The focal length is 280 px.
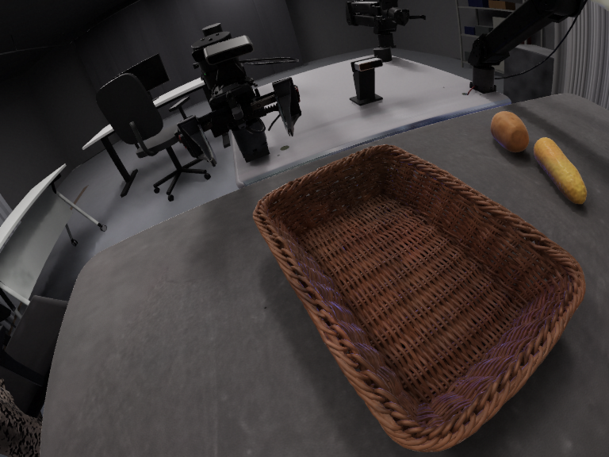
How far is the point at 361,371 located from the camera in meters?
0.15

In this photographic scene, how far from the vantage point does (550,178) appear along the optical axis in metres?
0.29

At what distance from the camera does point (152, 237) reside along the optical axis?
425 millimetres

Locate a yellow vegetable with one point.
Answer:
[550, 154]

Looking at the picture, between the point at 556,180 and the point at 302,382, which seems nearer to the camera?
the point at 302,382

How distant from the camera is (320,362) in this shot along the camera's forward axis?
21.7 cm

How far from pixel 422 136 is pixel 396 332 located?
372 millimetres

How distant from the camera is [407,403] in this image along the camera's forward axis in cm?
14.5

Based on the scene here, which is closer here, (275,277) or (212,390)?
(212,390)

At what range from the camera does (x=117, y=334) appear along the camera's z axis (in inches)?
11.25

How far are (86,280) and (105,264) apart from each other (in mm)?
51

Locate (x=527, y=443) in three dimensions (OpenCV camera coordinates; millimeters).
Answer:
(164, 158, 112)

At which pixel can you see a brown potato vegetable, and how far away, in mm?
(508, 129), 327 mm

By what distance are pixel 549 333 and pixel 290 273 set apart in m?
0.20

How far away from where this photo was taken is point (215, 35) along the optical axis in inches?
12.96

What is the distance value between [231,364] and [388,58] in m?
1.07

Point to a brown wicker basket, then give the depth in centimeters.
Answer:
[421, 420], 12.9 centimeters

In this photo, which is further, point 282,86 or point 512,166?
point 512,166

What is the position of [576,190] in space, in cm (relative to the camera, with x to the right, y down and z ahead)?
(34.7, -4.8, 23.3)

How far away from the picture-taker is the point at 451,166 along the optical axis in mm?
368
